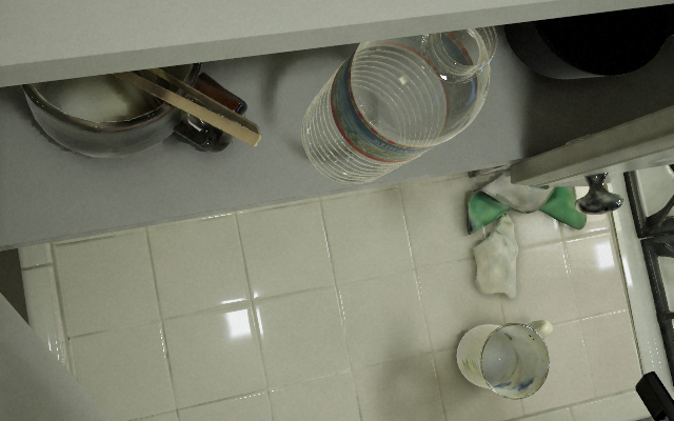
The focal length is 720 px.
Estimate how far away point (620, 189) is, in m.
1.059
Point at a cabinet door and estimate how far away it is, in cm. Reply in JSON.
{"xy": [597, 155], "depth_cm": 40.5}
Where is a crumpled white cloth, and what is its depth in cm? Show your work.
Position in the image: (495, 262)
Edge pixels: (493, 293), (496, 222)
Size in the image = √((496 − 493)² + (293 − 222)²) = 71 px
Real size ≈ 9.8 cm
Distance = focal length × real size ÷ size in the image = 720 × 9.8 ÷ 71 = 99.4 cm
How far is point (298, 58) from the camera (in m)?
0.462
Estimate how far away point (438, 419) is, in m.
0.947
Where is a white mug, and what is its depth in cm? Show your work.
Position in the image: (495, 361)
Edge pixels: (457, 359), (549, 359)
Size in the image = 549 − 457 = 92 px
Real size ≈ 11.6 cm
Distance = focal length × real size ÷ size in the image = 720 × 11.6 ÷ 92 = 90.8 cm
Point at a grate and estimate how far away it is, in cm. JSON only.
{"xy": [642, 226], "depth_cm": 104.8}
